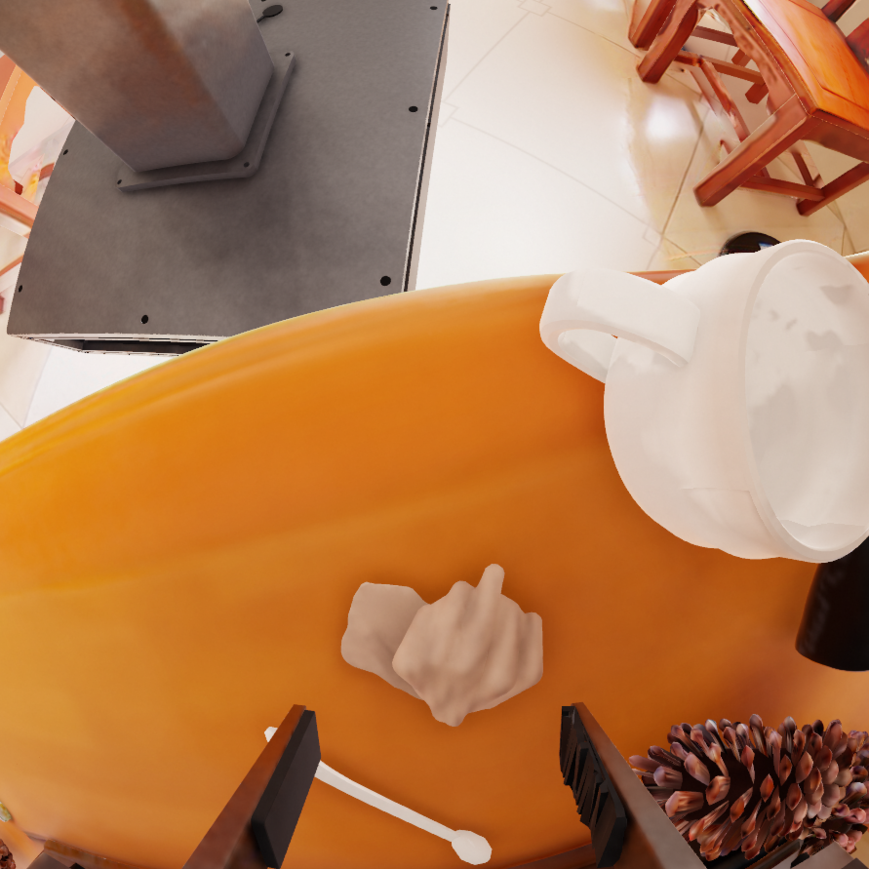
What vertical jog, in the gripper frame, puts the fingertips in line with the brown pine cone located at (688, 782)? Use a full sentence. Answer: Viewed through the wrist-mounted camera, the brown pine cone located at (688, 782) is displaced vertically from the gripper's boresight by 1.8 in down.
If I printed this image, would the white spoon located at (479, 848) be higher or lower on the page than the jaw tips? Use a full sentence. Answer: The white spoon located at (479, 848) is lower in the image.
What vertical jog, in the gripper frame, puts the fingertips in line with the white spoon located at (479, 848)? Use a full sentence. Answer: Viewed through the wrist-mounted camera, the white spoon located at (479, 848) is displaced vertically from the gripper's boresight by 3.9 in down.
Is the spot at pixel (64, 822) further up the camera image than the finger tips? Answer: No.
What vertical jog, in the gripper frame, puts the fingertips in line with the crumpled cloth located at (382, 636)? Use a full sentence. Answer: Viewed through the wrist-mounted camera, the crumpled cloth is displaced vertically from the gripper's boresight by 0.7 in up.
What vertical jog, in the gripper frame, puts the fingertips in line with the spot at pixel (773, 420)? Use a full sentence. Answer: Viewed through the wrist-mounted camera, the spot at pixel (773, 420) is displaced vertically from the gripper's boresight by 3.7 in up.
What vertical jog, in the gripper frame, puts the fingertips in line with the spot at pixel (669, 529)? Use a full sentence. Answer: Viewed through the wrist-mounted camera, the spot at pixel (669, 529) is displaced vertically from the gripper's boresight by 2.4 in up.
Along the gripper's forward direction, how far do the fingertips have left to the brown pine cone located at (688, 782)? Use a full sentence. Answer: Ignoring sideways offset, the brown pine cone located at (688, 782) is ahead of the fingertips along the gripper's axis by 0.2 in.
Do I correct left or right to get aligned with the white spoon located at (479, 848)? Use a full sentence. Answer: In this image, the white spoon located at (479, 848) sits on the gripper's right.
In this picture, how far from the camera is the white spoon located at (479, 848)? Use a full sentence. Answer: The z-distance from the camera to the white spoon located at (479, 848) is 5.3 in.
